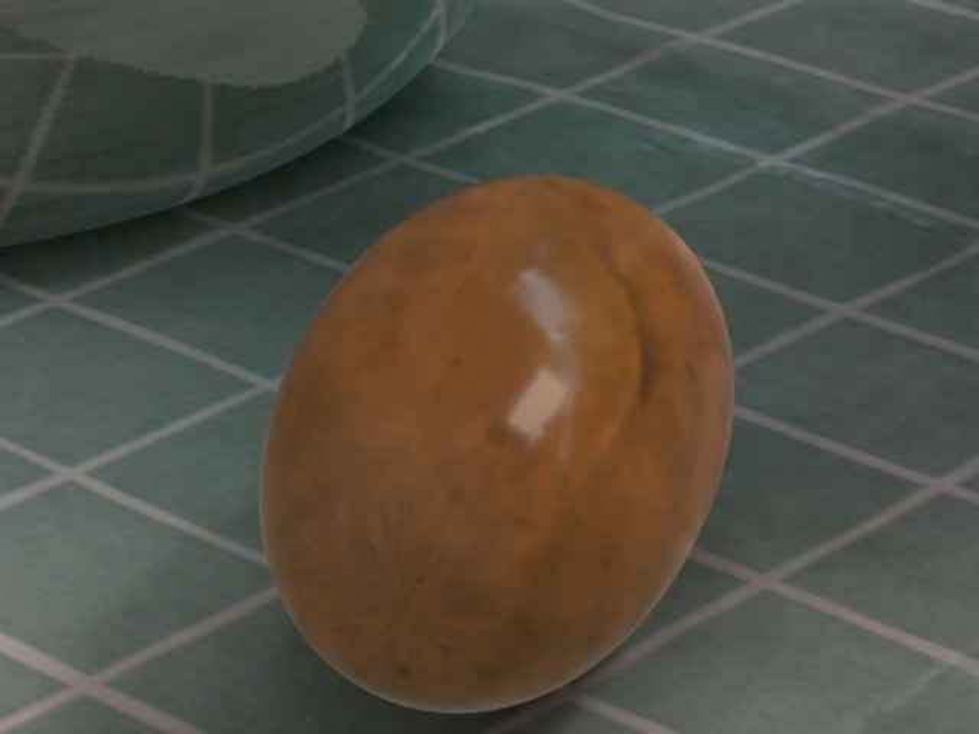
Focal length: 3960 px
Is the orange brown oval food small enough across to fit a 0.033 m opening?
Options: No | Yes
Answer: No
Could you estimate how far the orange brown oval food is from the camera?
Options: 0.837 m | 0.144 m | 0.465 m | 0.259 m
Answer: 0.465 m
